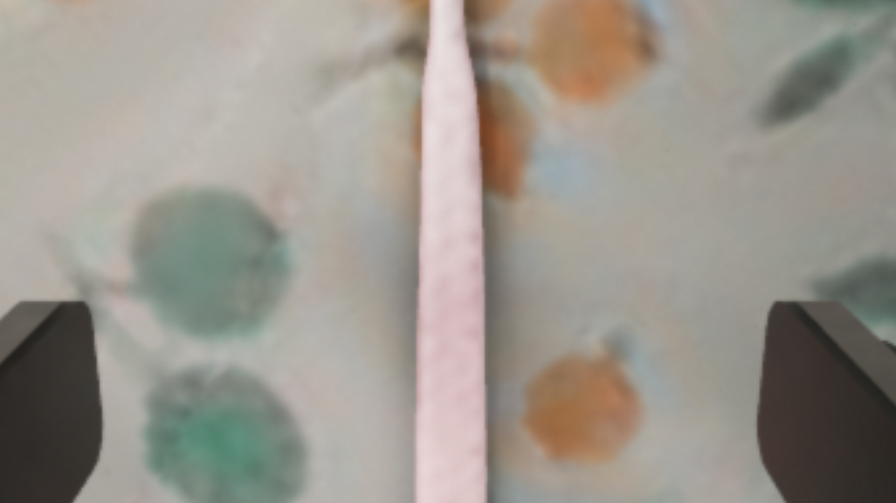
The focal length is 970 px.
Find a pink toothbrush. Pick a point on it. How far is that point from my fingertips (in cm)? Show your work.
Where the fingertips would meet: at (430, 355), depth: about 12.4 cm
Pink toothbrush: at (446, 72), depth: about 16.6 cm
Forward = object depth - fingertip depth = 16.6 - 12.4 = 4.2 cm
Right of the fingertips: about 0.2 cm
Down from the fingertips: about -4.2 cm
Distance = sqrt(forward^2 + right^2 + down^2) = sqrt(4.2^2 + 0.2^2 + (-4.2)^2) = 5.9 cm
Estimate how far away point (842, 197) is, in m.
0.180
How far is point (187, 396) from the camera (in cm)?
19.2
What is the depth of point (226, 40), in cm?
17.3
